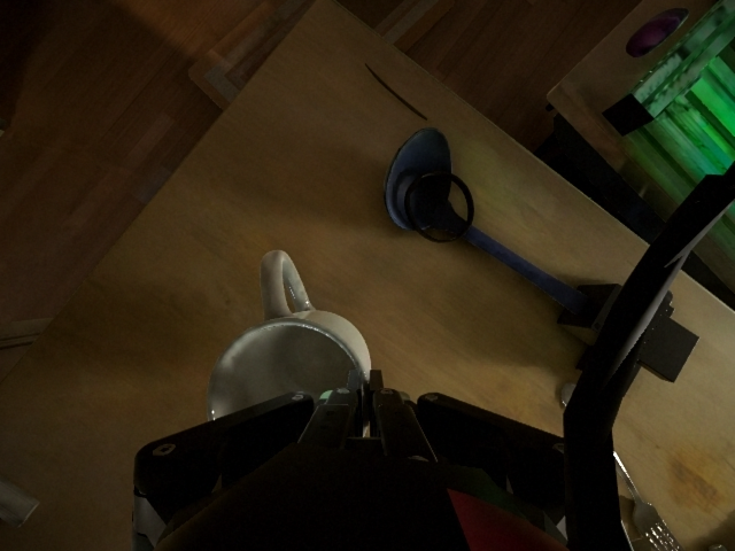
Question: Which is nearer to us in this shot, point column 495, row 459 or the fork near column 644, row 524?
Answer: point column 495, row 459

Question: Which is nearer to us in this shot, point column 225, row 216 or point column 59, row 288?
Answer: point column 225, row 216

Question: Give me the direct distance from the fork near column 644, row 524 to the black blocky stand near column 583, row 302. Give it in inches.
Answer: 9.1 inches

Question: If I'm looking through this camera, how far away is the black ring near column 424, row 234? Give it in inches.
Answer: 10.3 inches

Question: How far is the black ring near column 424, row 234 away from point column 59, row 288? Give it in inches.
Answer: 58.4 inches

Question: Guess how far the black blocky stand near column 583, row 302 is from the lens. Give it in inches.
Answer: 10.6 inches

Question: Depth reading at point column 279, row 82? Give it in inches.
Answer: 11.0 inches

